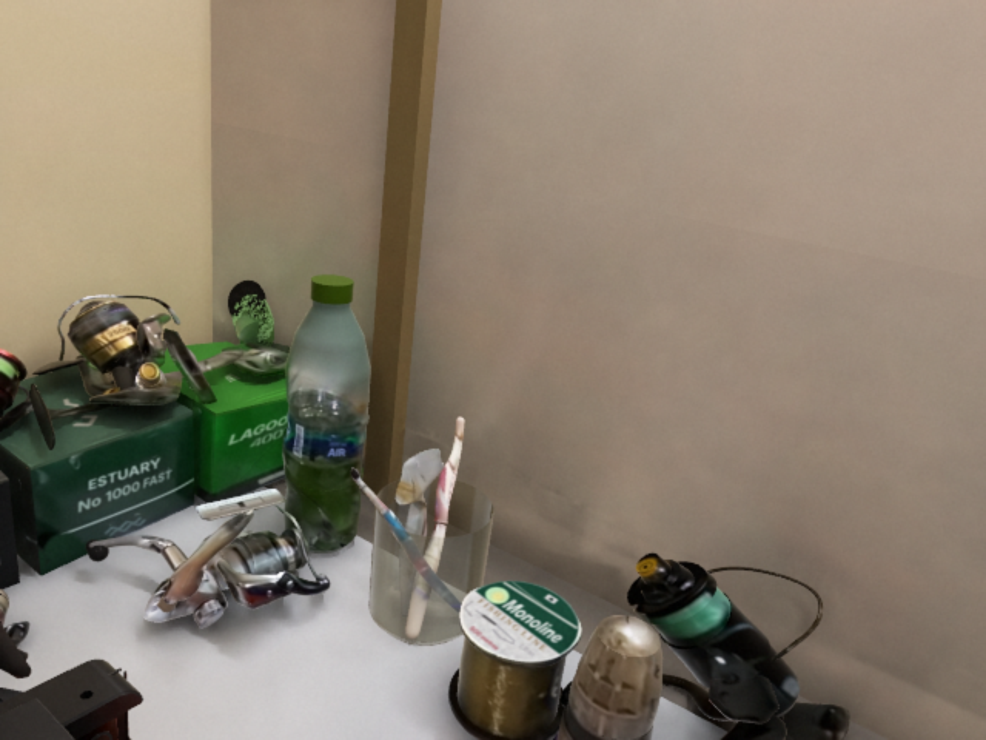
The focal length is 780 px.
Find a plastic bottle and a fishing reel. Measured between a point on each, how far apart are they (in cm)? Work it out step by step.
Plastic bottle: at (324, 407), depth ≈ 57.6 cm
Fishing reel: at (261, 557), depth ≈ 55.7 cm
Difference across the image ≈ 11.3 cm
Depth difference = 57.6 - 55.7 = 1.9 cm
Straight-line distance = sqrt(difference across the image^2 + depth difference^2) = sqrt(11.3^2 + 1.9^2) = 11.5 cm
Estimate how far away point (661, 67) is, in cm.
49.9
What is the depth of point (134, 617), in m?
0.532
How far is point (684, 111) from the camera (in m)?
0.497
